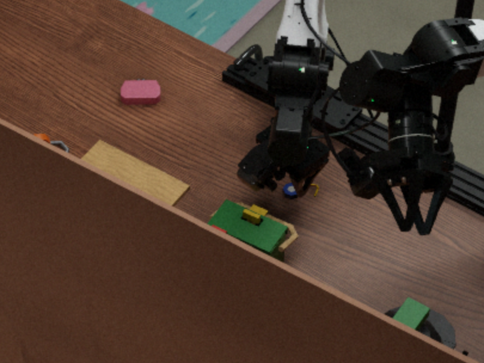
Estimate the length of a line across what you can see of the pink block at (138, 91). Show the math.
True span ≈ 6.6 cm
Endpoints: (121, 91), (159, 91)
Span in the image = 159 − 121 = 38 px
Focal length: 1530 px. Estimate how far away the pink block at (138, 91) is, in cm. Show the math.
Depth = focal length × true span / span in the image = 1530 × 6.6 / 38 = 265.7 cm
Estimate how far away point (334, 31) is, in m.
3.784
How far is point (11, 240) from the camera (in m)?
1.698
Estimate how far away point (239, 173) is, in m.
2.345
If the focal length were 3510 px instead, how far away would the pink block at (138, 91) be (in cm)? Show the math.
Depth = focal length × true span / span in the image = 3510 × 6.6 / 38 = 609.6 cm
